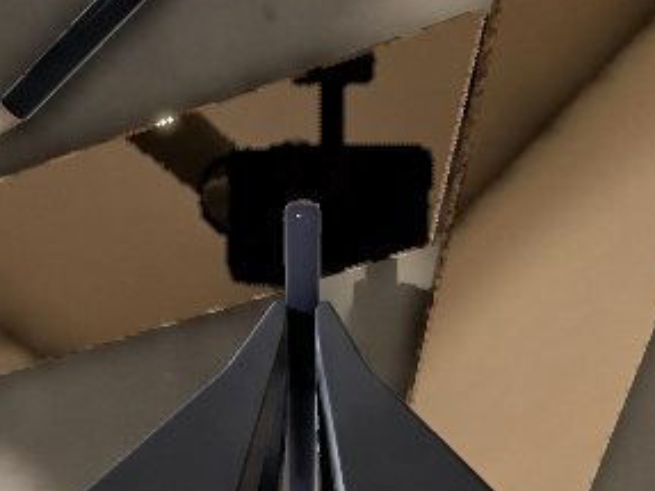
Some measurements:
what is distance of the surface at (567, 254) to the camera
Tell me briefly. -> Around 5.7 inches.
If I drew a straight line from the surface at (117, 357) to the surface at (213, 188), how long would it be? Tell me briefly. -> ~2.6 inches
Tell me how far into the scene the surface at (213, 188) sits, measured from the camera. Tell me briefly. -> 5.3 inches.
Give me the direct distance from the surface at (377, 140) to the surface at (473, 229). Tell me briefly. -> ~1.4 inches
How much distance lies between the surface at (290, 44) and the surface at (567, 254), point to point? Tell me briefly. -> That's roughly 3.6 inches.
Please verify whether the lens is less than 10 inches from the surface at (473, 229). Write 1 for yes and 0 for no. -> 1
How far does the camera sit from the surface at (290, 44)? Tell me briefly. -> Maybe 5.0 inches.
